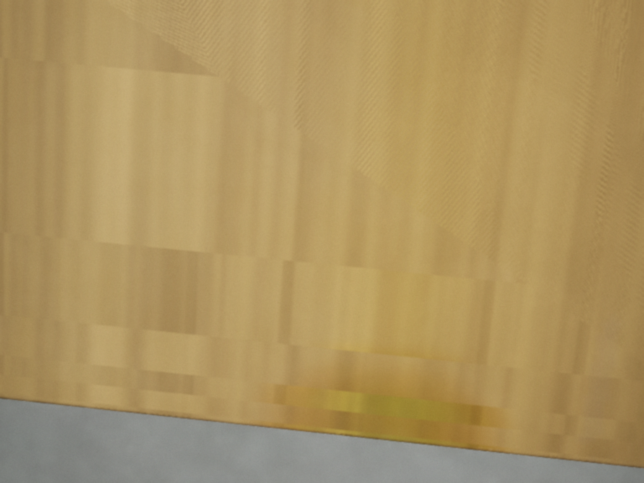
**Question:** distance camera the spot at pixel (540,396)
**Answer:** It's about 447 mm away.

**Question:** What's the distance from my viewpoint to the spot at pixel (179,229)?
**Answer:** The spot at pixel (179,229) sits about 443 mm away.

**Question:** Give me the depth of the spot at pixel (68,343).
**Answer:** Around 459 mm.

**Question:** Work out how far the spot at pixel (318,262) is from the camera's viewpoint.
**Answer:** It's roughly 441 mm from the lens.

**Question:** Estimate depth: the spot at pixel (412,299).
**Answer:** The spot at pixel (412,299) sits about 442 mm away.

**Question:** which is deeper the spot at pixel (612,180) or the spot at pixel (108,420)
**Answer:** The spot at pixel (108,420) is further.

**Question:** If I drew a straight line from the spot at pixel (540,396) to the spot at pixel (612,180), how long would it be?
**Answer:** Straight line: 75 mm.

